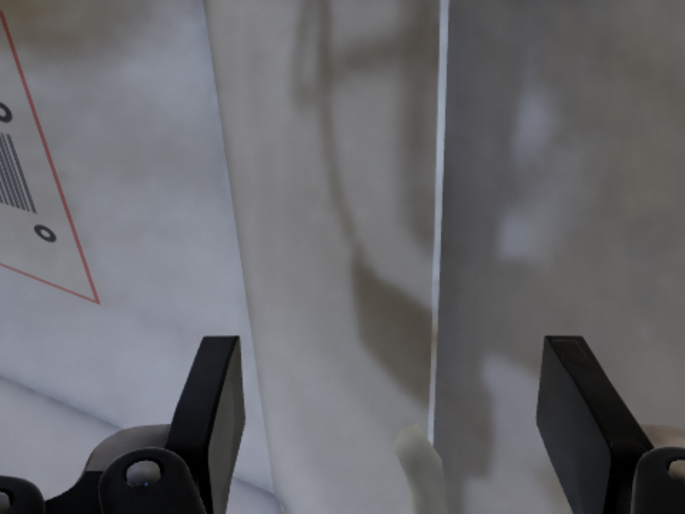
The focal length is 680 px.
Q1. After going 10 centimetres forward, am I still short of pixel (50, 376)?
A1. yes

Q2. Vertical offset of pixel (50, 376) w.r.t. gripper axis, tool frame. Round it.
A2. Jog 17 centimetres down.

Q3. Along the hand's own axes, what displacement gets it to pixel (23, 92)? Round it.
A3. The gripper should go 15 centimetres left, 3 centimetres up and 18 centimetres forward.

